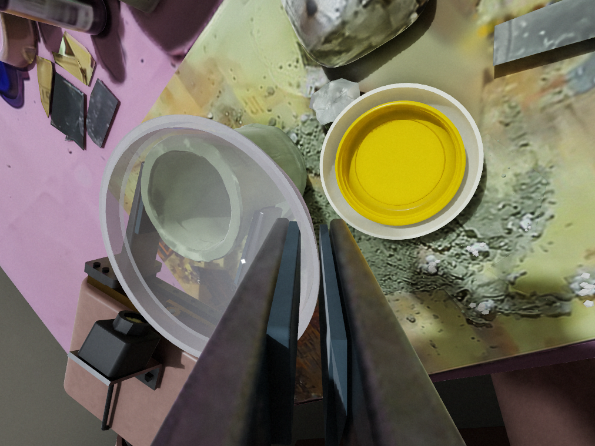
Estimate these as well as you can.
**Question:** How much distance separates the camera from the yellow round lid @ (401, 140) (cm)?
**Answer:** 15.6 centimetres

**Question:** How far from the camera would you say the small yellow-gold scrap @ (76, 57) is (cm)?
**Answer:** 24.4 centimetres

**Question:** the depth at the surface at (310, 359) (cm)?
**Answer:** 25.4 centimetres

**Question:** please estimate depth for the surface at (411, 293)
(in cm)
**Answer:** 19.5 centimetres

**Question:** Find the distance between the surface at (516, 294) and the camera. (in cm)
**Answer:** 16.8 centimetres

